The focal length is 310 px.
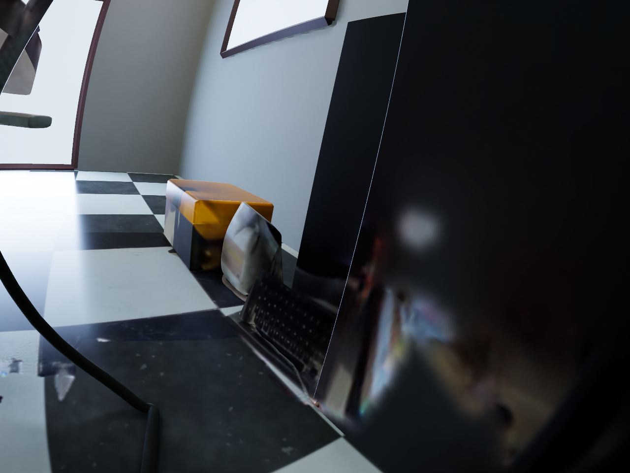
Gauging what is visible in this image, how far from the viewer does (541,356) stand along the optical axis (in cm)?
23.0

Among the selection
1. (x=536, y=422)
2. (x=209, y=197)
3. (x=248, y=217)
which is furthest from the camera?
(x=209, y=197)

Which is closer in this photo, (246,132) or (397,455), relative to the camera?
(397,455)

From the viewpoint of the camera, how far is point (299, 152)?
4.083 feet

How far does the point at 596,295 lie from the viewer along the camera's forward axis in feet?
0.64

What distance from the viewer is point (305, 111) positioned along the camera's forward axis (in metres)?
1.21

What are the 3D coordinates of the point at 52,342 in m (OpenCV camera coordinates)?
(-0.325, 0.131, 0.277)

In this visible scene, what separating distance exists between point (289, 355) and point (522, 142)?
52.7 cm

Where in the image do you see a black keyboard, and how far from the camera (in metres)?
[275, 316], 0.615 metres

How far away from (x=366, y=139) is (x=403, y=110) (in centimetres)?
21.9

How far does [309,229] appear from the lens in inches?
27.39

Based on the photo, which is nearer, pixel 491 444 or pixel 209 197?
pixel 491 444

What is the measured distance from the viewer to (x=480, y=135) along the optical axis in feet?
0.92

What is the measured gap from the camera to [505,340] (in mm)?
261

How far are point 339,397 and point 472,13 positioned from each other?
1.812 feet

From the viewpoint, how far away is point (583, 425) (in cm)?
18.3

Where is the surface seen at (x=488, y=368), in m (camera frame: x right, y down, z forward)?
(0.180, 0.138, 0.273)

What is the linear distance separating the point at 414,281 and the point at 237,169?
4.866 ft
